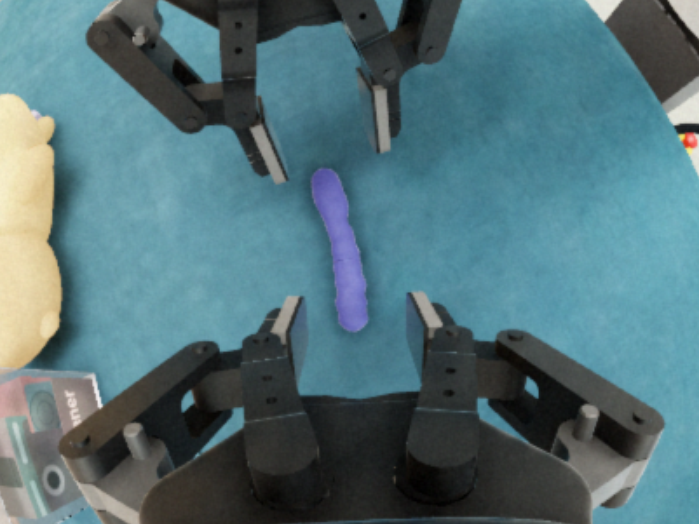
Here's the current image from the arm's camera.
> Depth-wise, which is further back, pixel x=457, y=47 or pixel x=527, y=366?
pixel x=457, y=47
> Depth-wise, which is further back, pixel x=230, y=425 or pixel x=600, y=42?
pixel x=600, y=42
> How far is pixel x=527, y=366 from pixel x=480, y=166?
177 mm
> In this photo, does the purple toy at x=323, y=188 lie less than 110 mm from the point the shot was taken from? Write 1 for yes and 0 for no.
0
